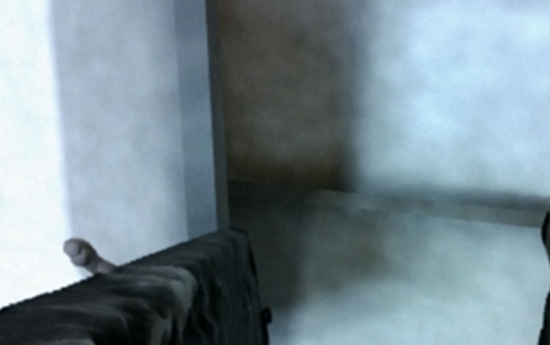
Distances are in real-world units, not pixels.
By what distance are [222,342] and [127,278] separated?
0.037 feet

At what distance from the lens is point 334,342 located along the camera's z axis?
117 mm

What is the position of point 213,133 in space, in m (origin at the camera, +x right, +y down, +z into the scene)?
(-0.005, -0.003, 0.074)

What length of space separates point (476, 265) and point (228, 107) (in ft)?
0.126

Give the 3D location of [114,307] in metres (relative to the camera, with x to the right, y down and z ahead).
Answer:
(-0.007, 0.006, 0.041)

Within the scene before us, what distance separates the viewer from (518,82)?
10.1 centimetres

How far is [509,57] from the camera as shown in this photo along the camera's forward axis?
10.1 cm

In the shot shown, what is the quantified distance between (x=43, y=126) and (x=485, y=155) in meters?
0.048

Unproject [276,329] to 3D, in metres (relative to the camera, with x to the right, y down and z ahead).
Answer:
(0.000, 0.021, 0.121)

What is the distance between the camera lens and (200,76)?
0.240ft

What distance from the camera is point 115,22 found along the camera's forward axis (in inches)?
3.13

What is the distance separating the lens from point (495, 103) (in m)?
0.103

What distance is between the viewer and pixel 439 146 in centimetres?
10.8

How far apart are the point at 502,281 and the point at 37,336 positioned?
0.249 feet

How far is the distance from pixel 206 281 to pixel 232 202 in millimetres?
65

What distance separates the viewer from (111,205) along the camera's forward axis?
3.33 inches

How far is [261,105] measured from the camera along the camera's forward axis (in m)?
0.118
